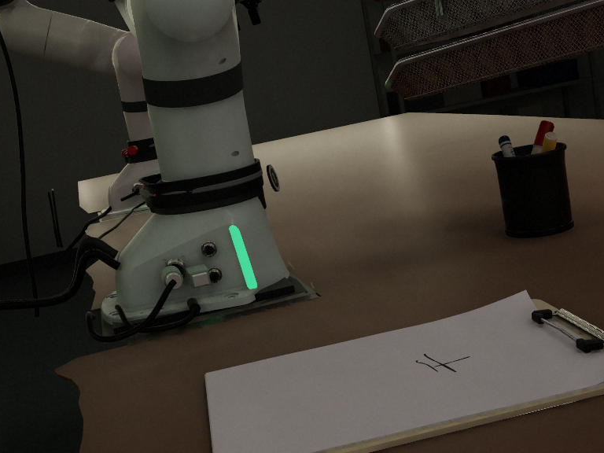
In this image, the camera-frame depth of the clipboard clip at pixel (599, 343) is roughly 67 centimetres.
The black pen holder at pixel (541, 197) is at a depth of 106 centimetres.
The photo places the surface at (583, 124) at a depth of 202 centimetres.
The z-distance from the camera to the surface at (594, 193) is 126 centimetres.
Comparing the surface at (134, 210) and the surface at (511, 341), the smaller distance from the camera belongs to the surface at (511, 341).
